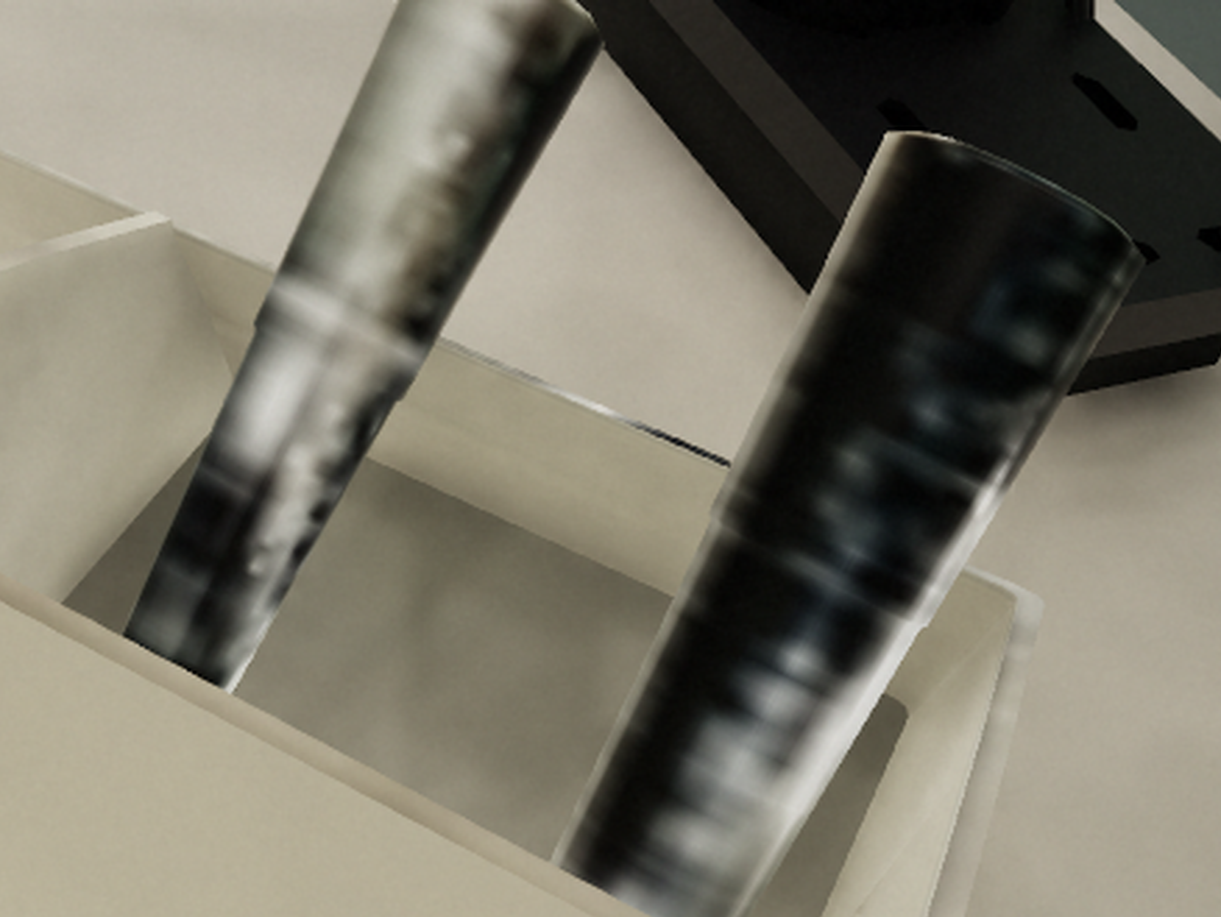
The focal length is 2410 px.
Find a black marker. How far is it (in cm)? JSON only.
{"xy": [904, 405], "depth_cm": 22.8}
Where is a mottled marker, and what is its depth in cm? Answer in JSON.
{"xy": [386, 207], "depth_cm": 24.2}
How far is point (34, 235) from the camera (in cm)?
30.0
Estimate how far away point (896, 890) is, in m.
0.214
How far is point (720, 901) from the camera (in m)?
0.238
